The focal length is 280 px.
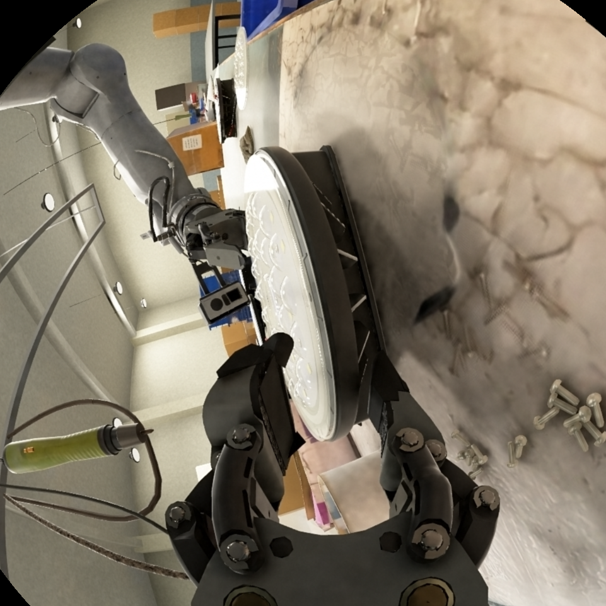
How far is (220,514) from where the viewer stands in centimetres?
4.9

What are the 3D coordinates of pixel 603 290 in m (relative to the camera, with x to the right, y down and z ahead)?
(0.069, -0.006, 0.037)

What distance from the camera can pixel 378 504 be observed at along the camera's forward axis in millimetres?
130

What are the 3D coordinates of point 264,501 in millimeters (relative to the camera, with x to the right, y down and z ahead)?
(-13, 58, 67)

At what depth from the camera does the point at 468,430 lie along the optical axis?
94 millimetres

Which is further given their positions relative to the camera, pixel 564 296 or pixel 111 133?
pixel 111 133

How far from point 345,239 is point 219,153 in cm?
156.2

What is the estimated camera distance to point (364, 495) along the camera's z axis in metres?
0.136

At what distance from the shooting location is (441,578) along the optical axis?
34 millimetres

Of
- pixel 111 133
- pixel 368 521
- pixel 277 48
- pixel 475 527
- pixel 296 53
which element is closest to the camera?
pixel 475 527

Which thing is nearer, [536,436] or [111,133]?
[536,436]

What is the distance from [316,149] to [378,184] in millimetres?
82

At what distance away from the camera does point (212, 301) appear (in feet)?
1.170

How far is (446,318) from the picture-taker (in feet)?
0.327

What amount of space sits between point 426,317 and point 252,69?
0.487m

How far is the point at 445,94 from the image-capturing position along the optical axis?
0.221 feet

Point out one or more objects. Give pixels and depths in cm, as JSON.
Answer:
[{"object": "green power screwdriver", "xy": [75, 442], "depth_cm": 21.3}]

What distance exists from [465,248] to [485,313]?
2.3 cm
